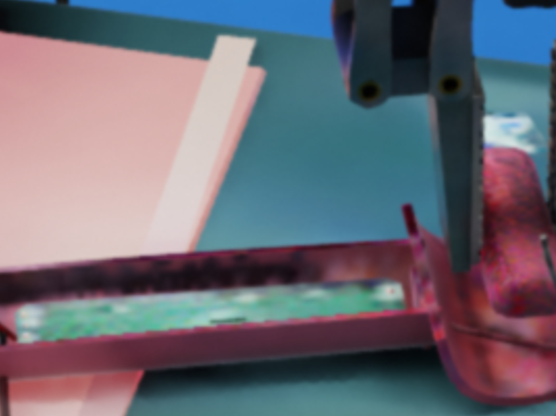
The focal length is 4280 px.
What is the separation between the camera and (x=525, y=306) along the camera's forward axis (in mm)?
1077

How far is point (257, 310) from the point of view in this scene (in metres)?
1.11

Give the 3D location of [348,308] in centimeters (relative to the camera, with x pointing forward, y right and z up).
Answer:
(111.5, 1.8, -2.6)

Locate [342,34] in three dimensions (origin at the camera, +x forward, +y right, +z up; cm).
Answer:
(106.7, 1.6, 4.3)

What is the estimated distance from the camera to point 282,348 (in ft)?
3.61

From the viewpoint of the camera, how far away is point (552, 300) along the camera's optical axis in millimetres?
1078

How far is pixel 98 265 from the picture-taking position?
1117mm

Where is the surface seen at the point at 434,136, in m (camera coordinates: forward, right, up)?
(1.086, 0.040, 0.018)

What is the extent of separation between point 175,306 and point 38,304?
0.04 m

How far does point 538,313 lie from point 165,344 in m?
0.10

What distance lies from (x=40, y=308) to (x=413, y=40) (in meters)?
0.13

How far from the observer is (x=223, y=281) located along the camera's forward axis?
112.3cm

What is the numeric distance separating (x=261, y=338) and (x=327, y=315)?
0.079ft

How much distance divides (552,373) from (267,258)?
81mm

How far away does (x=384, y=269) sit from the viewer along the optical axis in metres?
1.13

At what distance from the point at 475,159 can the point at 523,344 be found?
0.06 meters

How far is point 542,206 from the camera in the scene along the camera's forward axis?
1105 millimetres

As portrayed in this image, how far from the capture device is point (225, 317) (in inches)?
43.72
